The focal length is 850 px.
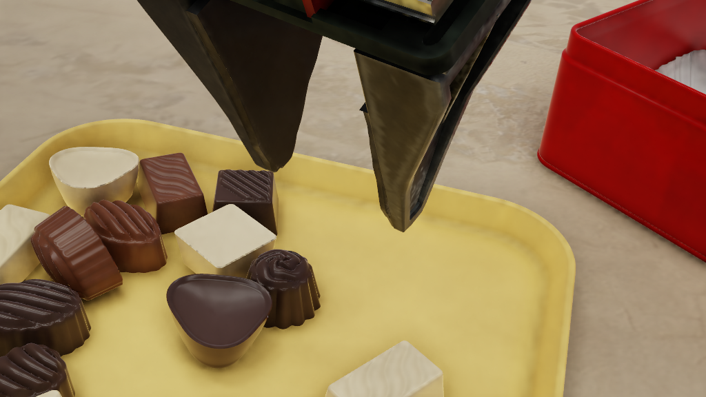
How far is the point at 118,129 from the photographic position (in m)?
0.371

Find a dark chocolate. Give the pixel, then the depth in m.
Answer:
(198, 300), 0.281 m

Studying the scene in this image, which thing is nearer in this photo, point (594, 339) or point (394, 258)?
point (594, 339)

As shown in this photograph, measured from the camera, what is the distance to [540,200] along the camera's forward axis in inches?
14.70

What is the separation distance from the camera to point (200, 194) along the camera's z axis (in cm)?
32.9

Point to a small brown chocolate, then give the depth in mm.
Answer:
(77,249), 290 mm

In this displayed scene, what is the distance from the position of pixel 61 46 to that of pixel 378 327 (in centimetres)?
26.3

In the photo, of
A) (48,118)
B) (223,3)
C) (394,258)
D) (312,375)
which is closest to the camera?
(223,3)

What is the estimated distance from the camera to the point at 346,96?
1.428 ft

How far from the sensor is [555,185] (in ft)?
1.258

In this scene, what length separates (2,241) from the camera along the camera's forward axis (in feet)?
0.984

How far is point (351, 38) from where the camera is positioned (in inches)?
6.98

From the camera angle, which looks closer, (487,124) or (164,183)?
(164,183)

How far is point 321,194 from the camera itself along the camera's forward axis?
1.172 feet

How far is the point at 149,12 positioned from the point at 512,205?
174 millimetres

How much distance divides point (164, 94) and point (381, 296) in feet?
0.582

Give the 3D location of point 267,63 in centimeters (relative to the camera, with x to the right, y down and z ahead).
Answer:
(-2.4, -3.8, 24.0)

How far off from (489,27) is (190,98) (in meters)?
0.265

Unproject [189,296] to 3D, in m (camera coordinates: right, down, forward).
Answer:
(-0.054, 0.032, 0.281)
